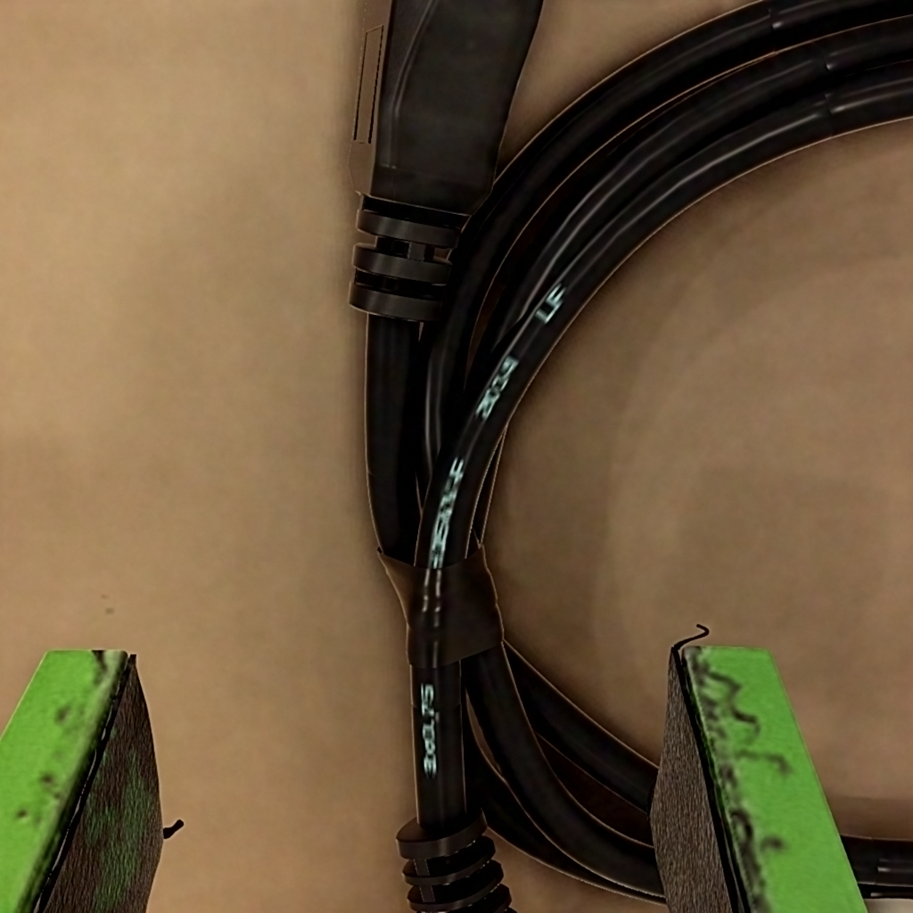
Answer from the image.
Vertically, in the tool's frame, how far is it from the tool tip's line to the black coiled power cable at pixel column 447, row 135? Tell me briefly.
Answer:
Around 1.8 inches up, I think.
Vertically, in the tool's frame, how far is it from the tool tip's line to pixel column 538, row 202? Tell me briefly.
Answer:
Around 1.4 inches up, I think.
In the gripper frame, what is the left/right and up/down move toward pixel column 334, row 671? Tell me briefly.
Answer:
It's 0.6 inches to the left and 1.4 inches down.
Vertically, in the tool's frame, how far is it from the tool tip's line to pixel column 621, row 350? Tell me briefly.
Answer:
Around 0.5 inches up, I think.
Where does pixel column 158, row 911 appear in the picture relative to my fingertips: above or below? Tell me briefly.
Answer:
In the picture, pixel column 158, row 911 is below the fingertips.
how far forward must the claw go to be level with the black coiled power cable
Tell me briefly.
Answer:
1.8 inches from the fingertips.
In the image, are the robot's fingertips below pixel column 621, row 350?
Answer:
Yes.
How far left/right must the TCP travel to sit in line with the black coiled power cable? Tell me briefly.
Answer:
It's 0.1 inches to the right.
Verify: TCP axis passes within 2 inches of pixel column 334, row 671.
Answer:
yes
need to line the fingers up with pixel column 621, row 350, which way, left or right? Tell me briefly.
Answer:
Hmm, right.
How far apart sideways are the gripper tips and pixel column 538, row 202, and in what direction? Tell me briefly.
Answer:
I'd say 0.6 inches to the right.
